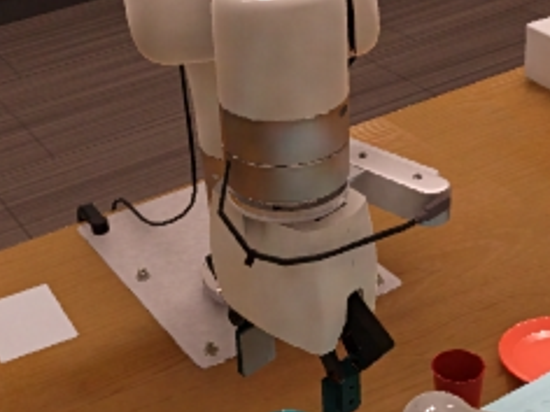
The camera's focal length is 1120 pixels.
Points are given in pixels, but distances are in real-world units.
the spot at [290, 166]–the spot at [103, 329] distance: 45.3 centimeters
Distance (the spot at [182, 252], the spot at [537, 266]): 35.1 centimeters
farther target (the spot at [287, 150], the spot at [534, 64]): The spot at [534, 64]
depth of the spot at [182, 252]: 115.0 centimeters
